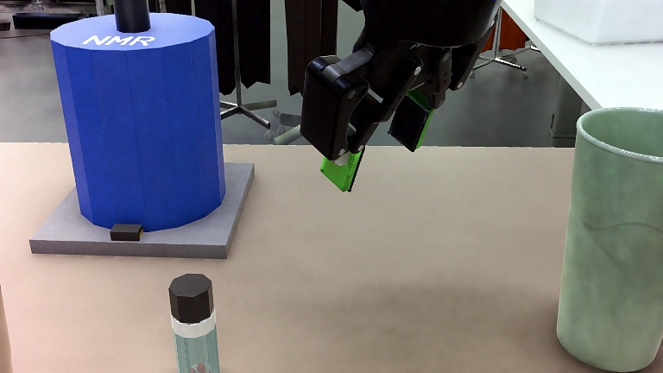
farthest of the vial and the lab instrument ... lab instrument
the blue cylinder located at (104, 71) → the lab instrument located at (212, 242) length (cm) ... 16
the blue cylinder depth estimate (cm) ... 53
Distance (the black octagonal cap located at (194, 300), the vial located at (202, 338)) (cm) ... 3
